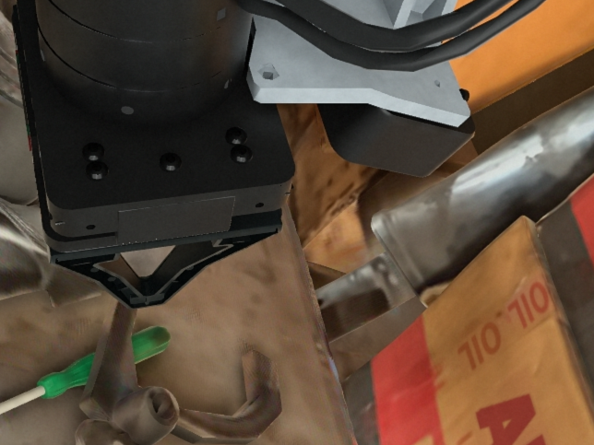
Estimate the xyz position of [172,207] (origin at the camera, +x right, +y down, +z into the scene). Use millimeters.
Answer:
(-32, -4, 254)

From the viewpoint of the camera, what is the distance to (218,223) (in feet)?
0.87

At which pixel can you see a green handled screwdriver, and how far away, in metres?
(83, 365), 0.592 metres

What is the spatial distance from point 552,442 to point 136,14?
89.9 centimetres

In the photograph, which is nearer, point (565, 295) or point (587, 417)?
point (587, 417)

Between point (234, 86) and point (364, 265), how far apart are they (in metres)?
1.12

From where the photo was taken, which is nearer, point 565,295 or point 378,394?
point 565,295

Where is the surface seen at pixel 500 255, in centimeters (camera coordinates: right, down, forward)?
(25.3, 4.1, 123.3)

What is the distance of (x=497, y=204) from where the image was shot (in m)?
1.27

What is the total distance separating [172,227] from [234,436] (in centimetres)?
39.7

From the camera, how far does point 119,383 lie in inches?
22.95

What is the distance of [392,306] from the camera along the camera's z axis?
4.567 ft

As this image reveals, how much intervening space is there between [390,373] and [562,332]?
30.4 cm

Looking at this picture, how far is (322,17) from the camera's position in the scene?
0.737 ft

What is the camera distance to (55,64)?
25.4 centimetres

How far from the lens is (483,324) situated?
3.946ft

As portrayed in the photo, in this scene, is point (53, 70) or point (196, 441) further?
point (196, 441)

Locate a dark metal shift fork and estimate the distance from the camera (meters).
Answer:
(110, 396), 0.572 meters

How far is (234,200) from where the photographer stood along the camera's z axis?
10.20 inches
